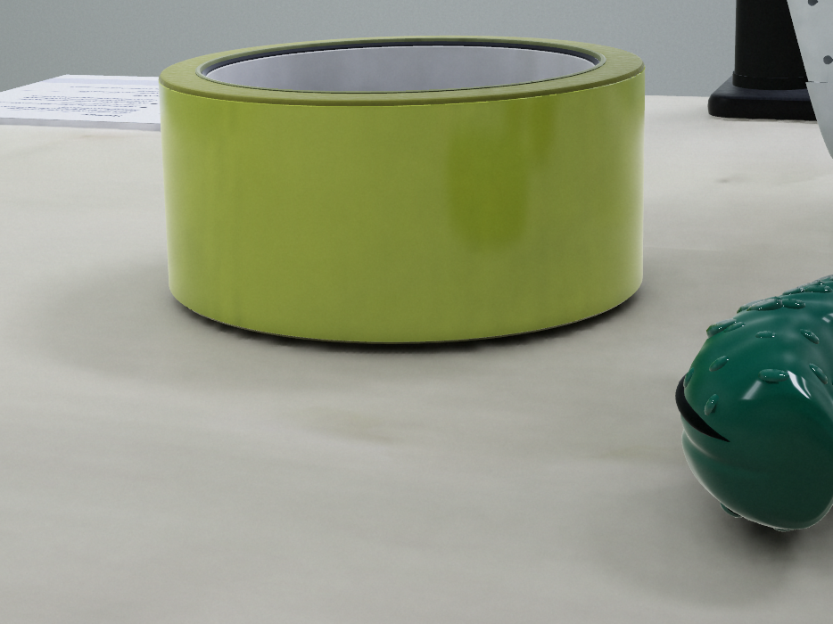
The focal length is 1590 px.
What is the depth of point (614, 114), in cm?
29.5
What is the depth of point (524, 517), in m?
0.215
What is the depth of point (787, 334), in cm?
20.4
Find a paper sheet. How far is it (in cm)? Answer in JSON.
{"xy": [118, 91], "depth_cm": 61.1}
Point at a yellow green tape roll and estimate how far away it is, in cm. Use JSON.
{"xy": [506, 238], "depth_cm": 28.5}
